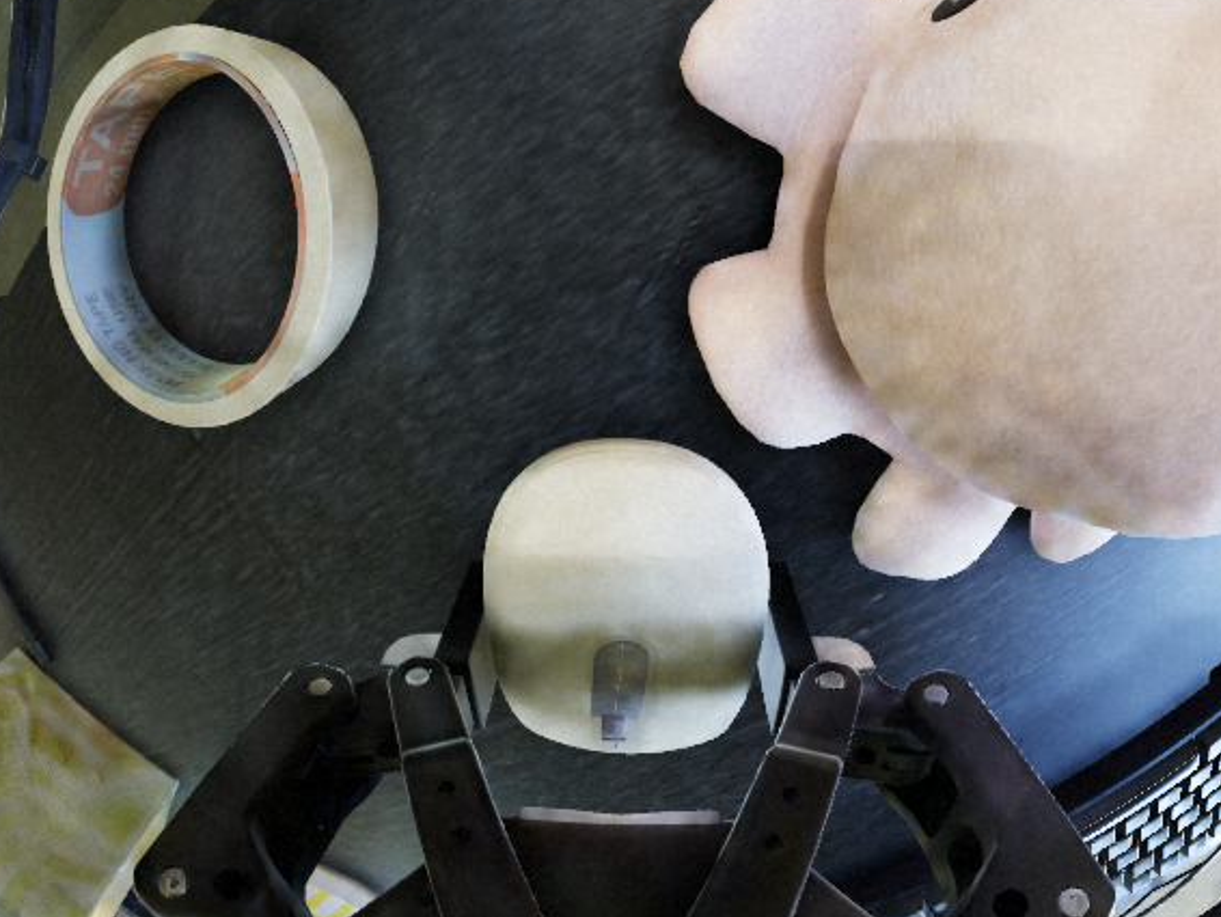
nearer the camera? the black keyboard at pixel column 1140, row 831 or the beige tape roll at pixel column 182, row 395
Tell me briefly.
Closer: the beige tape roll

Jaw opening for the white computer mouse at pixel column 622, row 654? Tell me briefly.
That'd be about 5.7 cm.

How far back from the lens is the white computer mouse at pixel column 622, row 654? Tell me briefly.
11.6 cm.

